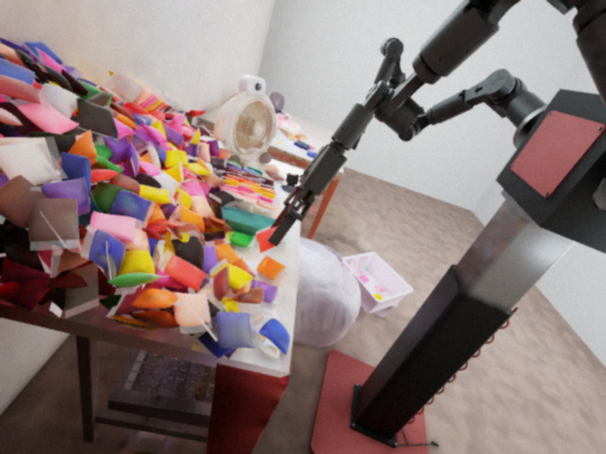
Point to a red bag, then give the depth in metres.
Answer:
(264,234), 0.691 metres

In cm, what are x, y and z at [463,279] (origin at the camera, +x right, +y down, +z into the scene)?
(46.0, 15.1, 90.2)

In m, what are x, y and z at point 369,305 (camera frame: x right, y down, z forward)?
(0.346, 0.410, 1.632)

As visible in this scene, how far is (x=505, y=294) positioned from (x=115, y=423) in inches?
45.57

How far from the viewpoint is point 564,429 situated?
1.60 metres

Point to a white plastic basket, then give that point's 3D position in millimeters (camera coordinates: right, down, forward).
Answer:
(383, 277), at (486, 304, 1887)

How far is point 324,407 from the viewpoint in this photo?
1.26 meters

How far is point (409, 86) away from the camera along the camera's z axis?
0.59m

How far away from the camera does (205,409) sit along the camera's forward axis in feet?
3.38

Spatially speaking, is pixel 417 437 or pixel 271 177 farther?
pixel 417 437

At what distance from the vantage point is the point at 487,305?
0.87m

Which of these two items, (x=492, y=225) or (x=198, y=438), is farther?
(x=198, y=438)

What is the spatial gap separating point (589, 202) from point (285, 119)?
6.421 ft

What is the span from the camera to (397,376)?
106.6cm

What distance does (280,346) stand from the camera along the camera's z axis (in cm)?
50.0

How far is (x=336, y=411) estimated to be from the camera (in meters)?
1.26

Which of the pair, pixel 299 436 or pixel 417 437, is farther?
pixel 417 437

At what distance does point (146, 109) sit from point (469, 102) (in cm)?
103.1

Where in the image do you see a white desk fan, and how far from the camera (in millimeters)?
(235,130), 991 millimeters

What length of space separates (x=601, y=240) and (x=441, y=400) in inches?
46.30
